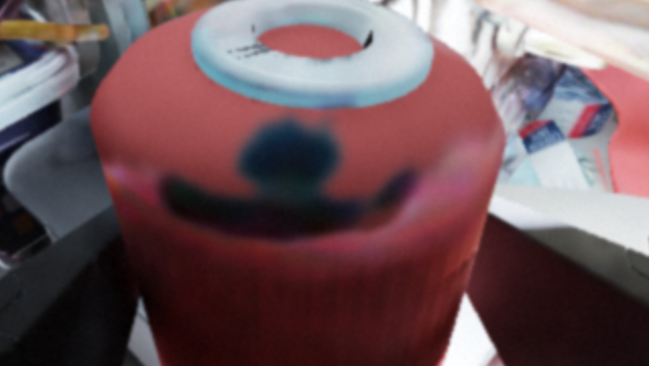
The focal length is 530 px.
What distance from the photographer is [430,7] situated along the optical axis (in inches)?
7.75

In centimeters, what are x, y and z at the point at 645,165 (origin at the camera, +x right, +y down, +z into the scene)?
(21.6, -1.5, 40.9)

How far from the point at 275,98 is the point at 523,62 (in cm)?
28.9

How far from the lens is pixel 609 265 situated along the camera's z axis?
0.078 metres

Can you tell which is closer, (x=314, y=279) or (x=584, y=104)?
(x=314, y=279)

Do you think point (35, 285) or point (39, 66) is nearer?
point (35, 285)

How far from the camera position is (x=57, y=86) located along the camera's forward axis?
0.831 ft

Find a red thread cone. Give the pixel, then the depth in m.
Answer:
(363, 216), 0.064 m

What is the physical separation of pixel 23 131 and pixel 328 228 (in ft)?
0.843

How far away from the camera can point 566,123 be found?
428mm

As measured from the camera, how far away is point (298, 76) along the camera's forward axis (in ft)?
0.198

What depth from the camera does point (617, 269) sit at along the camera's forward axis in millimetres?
77

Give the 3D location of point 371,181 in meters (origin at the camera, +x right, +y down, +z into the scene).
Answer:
(0.005, 0.000, 0.063)

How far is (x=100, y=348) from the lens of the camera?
7.9cm

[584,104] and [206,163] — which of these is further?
[584,104]

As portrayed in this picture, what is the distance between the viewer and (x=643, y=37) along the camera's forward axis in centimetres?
10.7

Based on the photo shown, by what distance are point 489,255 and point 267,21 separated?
0.056 metres

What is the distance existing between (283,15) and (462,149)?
0.029m
